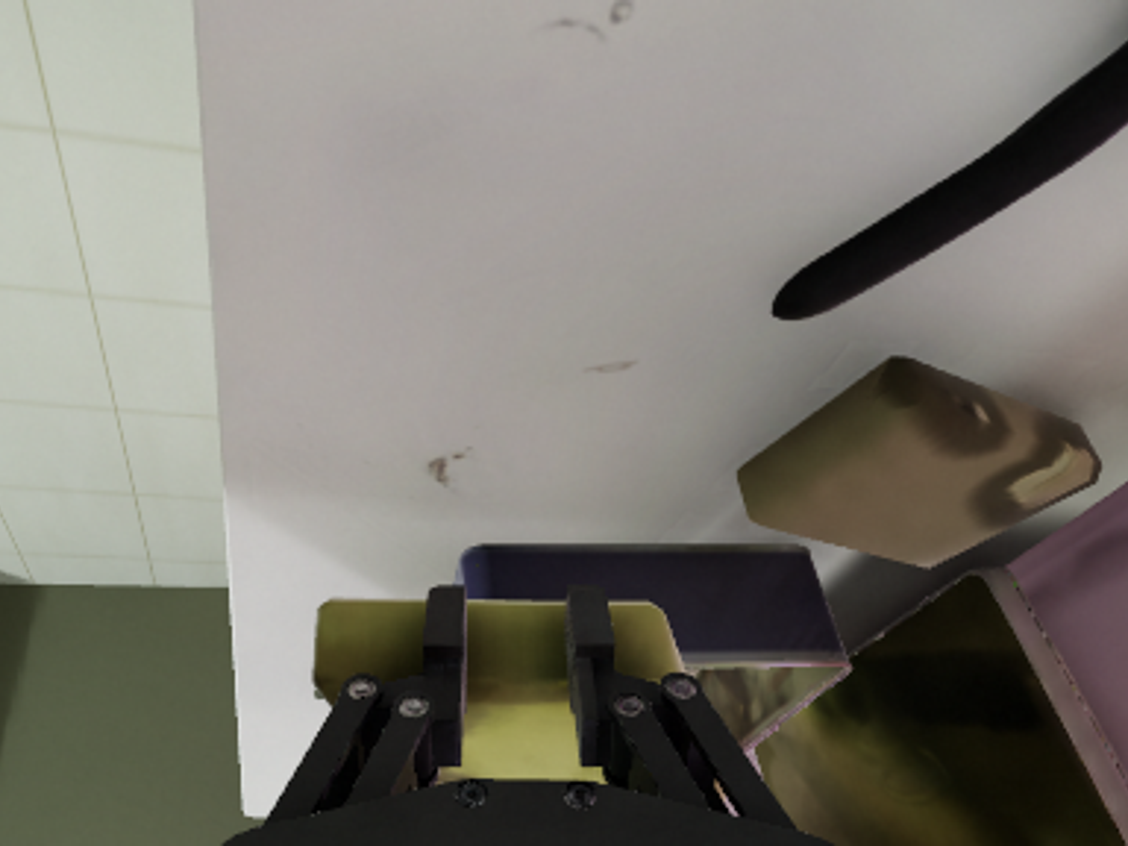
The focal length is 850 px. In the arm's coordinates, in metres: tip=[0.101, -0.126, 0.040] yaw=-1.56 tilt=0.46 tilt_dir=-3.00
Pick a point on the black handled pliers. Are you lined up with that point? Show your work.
Black handled pliers: pixel (1079, 113)
Spot straight below the gripper: (488, 339)
Gap right in the image ≈ 0.115 m
Gap up in the image ≈ 0.066 m
Image right, in the arm's axes = (cos(yaw), sin(yaw)) = (cos(-1.56), sin(-1.56)) = (0.011, -1.000)
Image up, in the arm's axes = (-sin(yaw), cos(yaw)) = (1.000, 0.011)
Move = gap right × image right + gap up × image up = 0.115 × (0.011, -1.000) + 0.066 × (1.000, 0.011) = (0.067, -0.114) m
Target = tip + move = (0.101, -0.126) + (0.067, -0.114) = (0.168, -0.240) m
Length of the move = √(0.067² + (-0.114)²) = 0.132 m
Lined up (within 0.02 m)? 0.132 ≥ 0.02, so no
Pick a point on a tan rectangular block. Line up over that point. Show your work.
Tan rectangular block: pixel (938, 474)
Spot straight below the gripper: (488, 339)
Gap right in the image ≈ 0.129 m
Gap up in the image ≈ -0.044 m
Image right, in the arm's axes = (cos(yaw), sin(yaw)) = (cos(-1.56), sin(-1.56)) = (0.011, -1.000)
Image up, in the arm's axes = (-sin(yaw), cos(yaw)) = (1.000, 0.011)
Move = gap right × image right + gap up × image up = 0.129 × (0.011, -1.000) + (-0.044) × (1.000, 0.011) = (-0.043, -0.129) m
Target = tip + move = (0.101, -0.126) + (-0.043, -0.129) = (0.058, -0.255) m
Length of the move = √((-0.043)² + (-0.129)²) = 0.136 m
Lined up already (within 0.02 m)? 0.136 ≥ 0.02, so no
